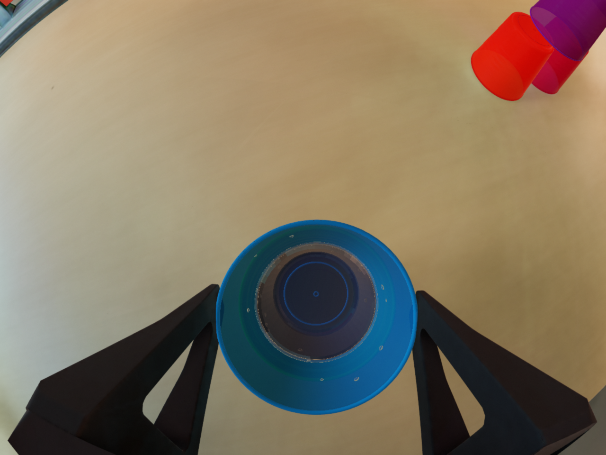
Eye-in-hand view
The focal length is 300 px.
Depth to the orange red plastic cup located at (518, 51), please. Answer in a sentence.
The orange red plastic cup located at (518, 51) appears at a camera distance of 19.5 cm.
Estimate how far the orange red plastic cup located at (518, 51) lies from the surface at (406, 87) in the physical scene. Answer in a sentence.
The segment joining the surface at (406, 87) and the orange red plastic cup located at (518, 51) has a length of 12.5 cm.
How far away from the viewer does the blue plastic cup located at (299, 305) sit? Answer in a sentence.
Relative to the camera, the blue plastic cup located at (299, 305) sits at a depth of 14.8 cm.
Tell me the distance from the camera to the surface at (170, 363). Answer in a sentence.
The surface at (170, 363) has a depth from the camera of 6.9 cm.
